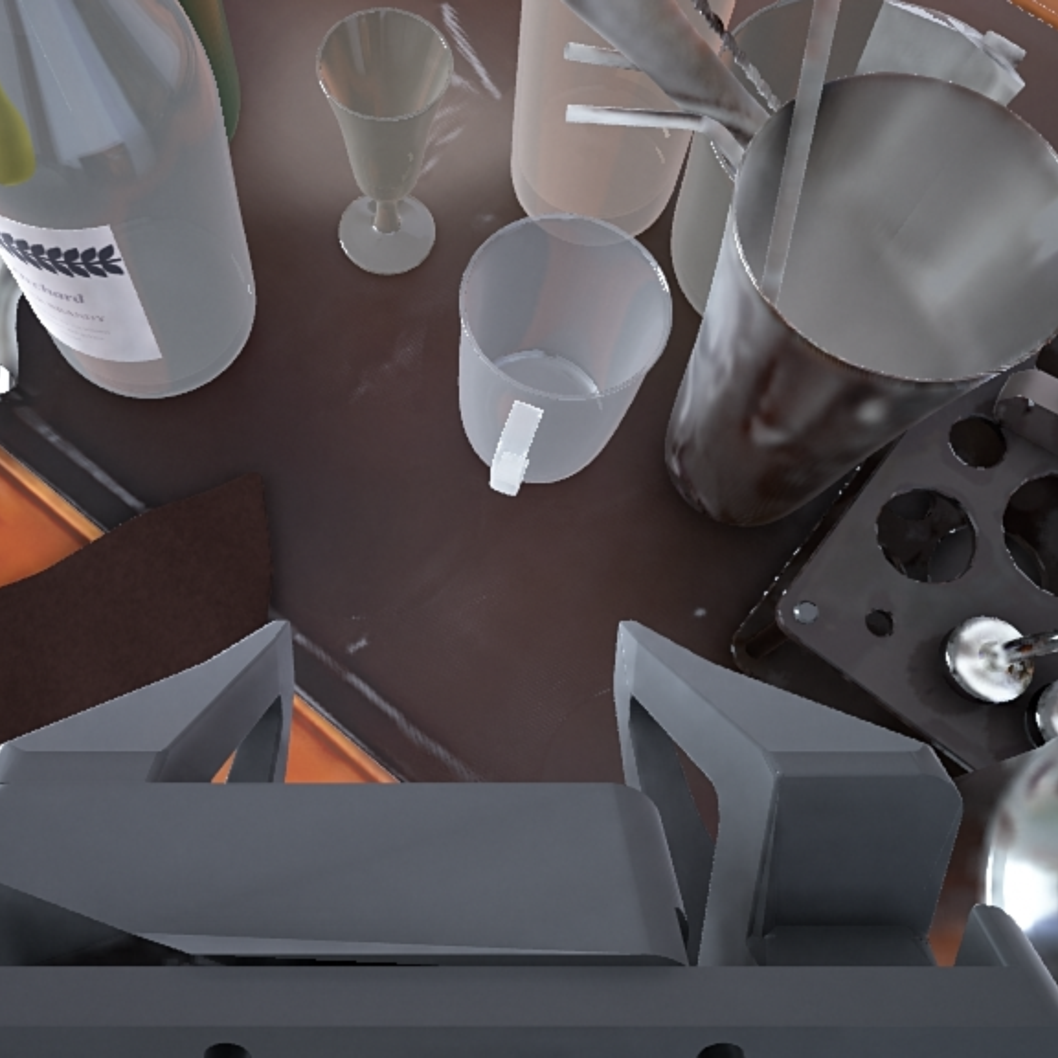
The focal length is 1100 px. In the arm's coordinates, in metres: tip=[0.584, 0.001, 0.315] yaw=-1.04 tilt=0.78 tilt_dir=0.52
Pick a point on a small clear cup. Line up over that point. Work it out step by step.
Small clear cup: at (542, 395)
Where the gripper would land: (442, 768)
Offset right in the picture ≈ 0.032 m
Offset up in the picture ≈ 0.109 m
Picture right, in the arm's axes = (cos(yaw), sin(yaw)) = (cos(-1.04), sin(-1.04)) = (0.506, -0.862)
Picture up, in the arm's axes = (-sin(yaw), cos(yaw)) = (0.862, 0.506)
Move = offset right × picture right + offset up × picture up = 0.032 × (0.506, -0.862) + 0.109 × (0.862, 0.506) = (0.110, 0.028) m
Goal = tip + move = (0.584, 0.001) + (0.110, 0.028) = (0.694, 0.029) m
Distance to move = √(0.110² + 0.028²) = 0.114 m
Lined up already (within 0.02 m)? 0.114 ≥ 0.02, so no
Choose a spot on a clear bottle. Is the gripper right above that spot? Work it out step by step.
Clear bottle: at (125, 245)
Where the gripper would land: (442, 768)
Offset right in the picture ≈ -0.100 m
Offset up in the picture ≈ 0.152 m
Picture right, in the arm's axes = (cos(yaw), sin(yaw)) = (cos(-1.04), sin(-1.04)) = (0.506, -0.862)
Picture up, in the arm's axes = (-sin(yaw), cos(yaw)) = (0.862, 0.506)
Move = offset right × picture right + offset up × picture up = -0.100 × (0.506, -0.862) + 0.152 × (0.862, 0.506) = (0.080, 0.163) m
Goal = tip + move = (0.584, 0.001) + (0.080, 0.163) = (0.664, 0.164) m
Distance to move = √(0.080² + 0.163²) = 0.182 m
Lined up (within 0.02 m)? 0.182 ≥ 0.02, so no
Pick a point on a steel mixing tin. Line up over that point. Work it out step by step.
Steel mixing tin: at (877, 333)
Where the gripper would land: (442, 768)
Offset right in the picture ≈ 0.151 m
Offset up in the picture ≈ 0.141 m
Picture right, in the arm's axes = (cos(yaw), sin(yaw)) = (cos(-1.04), sin(-1.04)) = (0.506, -0.862)
Picture up, in the arm's axes = (-sin(yaw), cos(yaw)) = (0.862, 0.506)
Move = offset right × picture right + offset up × picture up = 0.151 × (0.506, -0.862) + 0.141 × (0.862, 0.506) = (0.198, -0.059) m
Goal = tip + move = (0.584, 0.001) + (0.198, -0.059) = (0.782, -0.058) m
Distance to move = √(0.198² + (-0.059)²) = 0.207 m
Lined up already (within 0.02 m)? 0.207 ≥ 0.02, so no
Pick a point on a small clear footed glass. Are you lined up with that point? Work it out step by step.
Small clear footed glass: at (393, 87)
Where the gripper would land: (442, 768)
Offset right in the picture ≈ -0.017 m
Offset up in the picture ≈ 0.243 m
Picture right, in the arm's axes = (cos(yaw), sin(yaw)) = (cos(-1.04), sin(-1.04)) = (0.506, -0.862)
Picture up, in the arm's axes = (-sin(yaw), cos(yaw)) = (0.862, 0.506)
Move = offset right × picture right + offset up × picture up = -0.017 × (0.506, -0.862) + 0.243 × (0.862, 0.506) = (0.201, 0.138) m
Goal = tip + move = (0.584, 0.001) + (0.201, 0.138) = (0.785, 0.139) m
Distance to move = √(0.201² + 0.138²) = 0.244 m
Lined up (within 0.02 m)? 0.244 ≥ 0.02, so no
